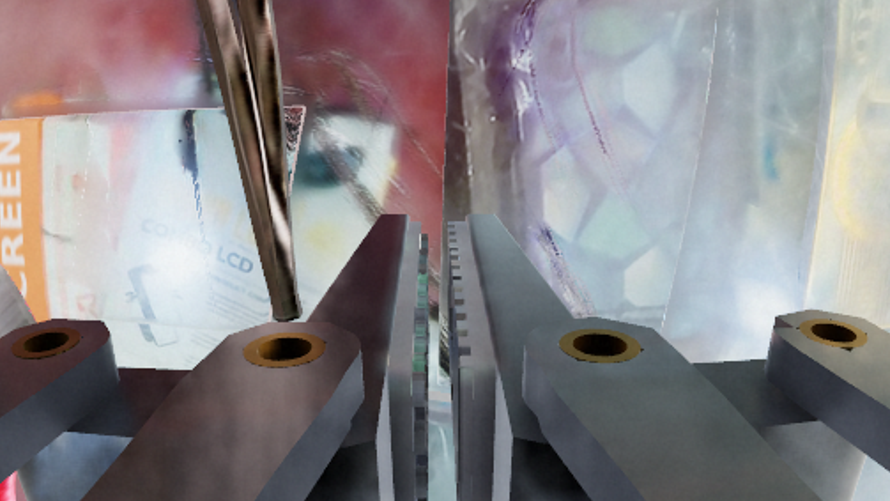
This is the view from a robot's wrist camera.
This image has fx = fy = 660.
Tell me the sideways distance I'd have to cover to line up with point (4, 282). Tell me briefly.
Taken left-right from the claw, point (4, 282) is located 9 cm to the left.
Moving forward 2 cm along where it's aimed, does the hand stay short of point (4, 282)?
No
